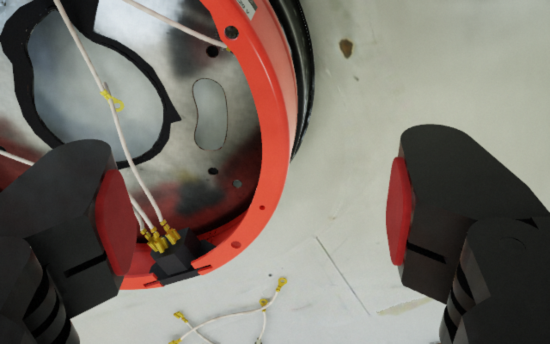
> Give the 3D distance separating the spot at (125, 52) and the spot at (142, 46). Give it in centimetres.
I get 0.9 centimetres.
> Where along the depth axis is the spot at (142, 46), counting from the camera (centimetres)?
It's 21.1 centimetres away.
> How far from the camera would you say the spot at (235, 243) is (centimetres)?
Close to 24.9 centimetres.
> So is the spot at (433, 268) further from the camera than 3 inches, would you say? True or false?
true
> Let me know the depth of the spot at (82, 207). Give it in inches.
5.1 inches, roughly.
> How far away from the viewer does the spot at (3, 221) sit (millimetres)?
Roughly 125 millimetres from the viewpoint.
